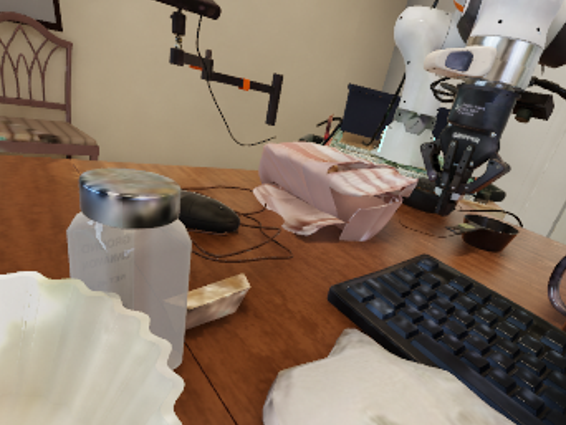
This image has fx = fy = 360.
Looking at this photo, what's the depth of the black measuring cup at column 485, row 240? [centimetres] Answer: around 52.1 centimeters
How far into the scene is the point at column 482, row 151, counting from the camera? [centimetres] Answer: around 48.4 centimeters
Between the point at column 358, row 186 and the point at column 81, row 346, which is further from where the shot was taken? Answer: the point at column 358, row 186
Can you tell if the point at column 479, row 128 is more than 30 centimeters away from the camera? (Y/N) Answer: Y
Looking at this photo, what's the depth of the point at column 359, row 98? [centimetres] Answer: around 165.1 centimeters
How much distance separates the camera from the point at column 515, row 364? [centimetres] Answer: around 23.7 centimeters
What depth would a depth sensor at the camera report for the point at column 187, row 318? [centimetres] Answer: around 23.1 centimeters
